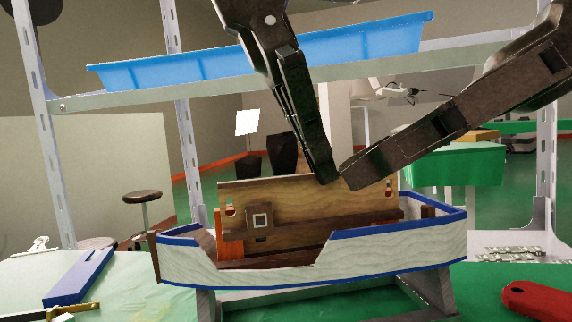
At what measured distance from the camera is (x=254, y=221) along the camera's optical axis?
1.061 ft

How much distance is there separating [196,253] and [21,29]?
0.585 metres

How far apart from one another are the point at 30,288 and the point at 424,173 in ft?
6.167

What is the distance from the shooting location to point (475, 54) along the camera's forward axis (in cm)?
45.4

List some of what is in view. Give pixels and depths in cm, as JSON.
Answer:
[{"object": "black handle", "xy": [18, 317], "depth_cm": 40.5}, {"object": "hull", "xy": [439, 245], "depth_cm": 33.1}, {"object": "binder clip", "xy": [38, 245], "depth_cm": 68.9}, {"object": "blue slotted plank", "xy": [72, 293], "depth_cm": 46.0}]

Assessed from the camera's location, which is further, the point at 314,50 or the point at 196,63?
the point at 196,63

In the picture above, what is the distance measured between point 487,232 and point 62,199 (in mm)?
986

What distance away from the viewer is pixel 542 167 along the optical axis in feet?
2.930

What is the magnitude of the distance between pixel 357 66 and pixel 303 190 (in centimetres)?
23.7

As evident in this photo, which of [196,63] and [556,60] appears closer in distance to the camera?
[556,60]

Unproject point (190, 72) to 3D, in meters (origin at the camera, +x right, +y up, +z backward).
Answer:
(-0.153, 0.142, -0.577)

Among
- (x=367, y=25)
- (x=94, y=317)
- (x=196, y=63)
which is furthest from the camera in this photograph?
(x=196, y=63)

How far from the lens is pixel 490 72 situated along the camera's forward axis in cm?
20.8

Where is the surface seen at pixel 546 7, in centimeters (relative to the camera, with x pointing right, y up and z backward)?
(16.1, 9.5, -22.1)

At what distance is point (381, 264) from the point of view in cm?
32.4

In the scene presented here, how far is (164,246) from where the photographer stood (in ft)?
1.115

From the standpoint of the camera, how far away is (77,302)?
0.462m

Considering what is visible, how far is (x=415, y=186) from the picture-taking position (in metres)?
2.010
